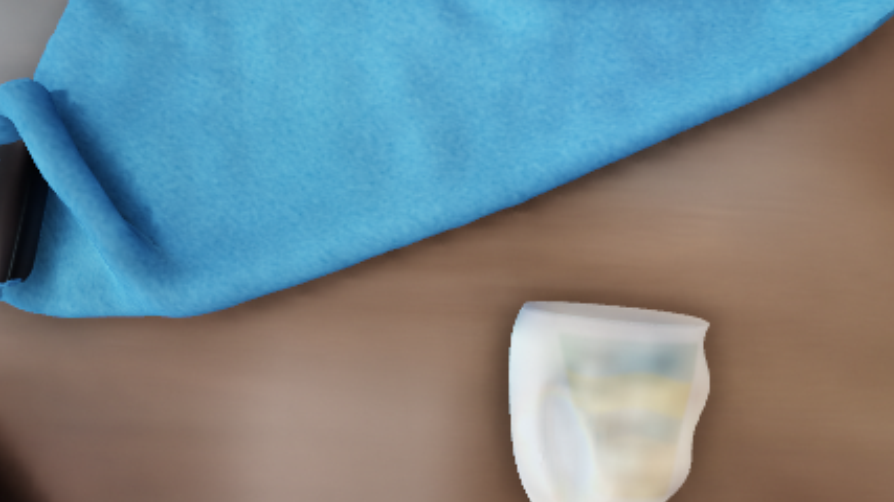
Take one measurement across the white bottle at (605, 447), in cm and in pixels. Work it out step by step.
Actual size ≈ 5.7 cm
Opposite edges: (513, 441), (690, 454)
Apparent size = sqrt((690 - 513)^2 + (454 - 441)^2) = 177 px
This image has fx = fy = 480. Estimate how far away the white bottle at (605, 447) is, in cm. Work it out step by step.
Depth = focal length * actual size / apparent size = 480 * 5.7 / 177 = 15.5 cm
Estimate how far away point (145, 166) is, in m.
0.16
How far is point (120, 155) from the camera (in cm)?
15.8
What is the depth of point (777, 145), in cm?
16.2
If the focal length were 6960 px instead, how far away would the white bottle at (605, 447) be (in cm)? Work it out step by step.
Depth = focal length * actual size / apparent size = 6960 * 5.7 / 177 = 224.1 cm
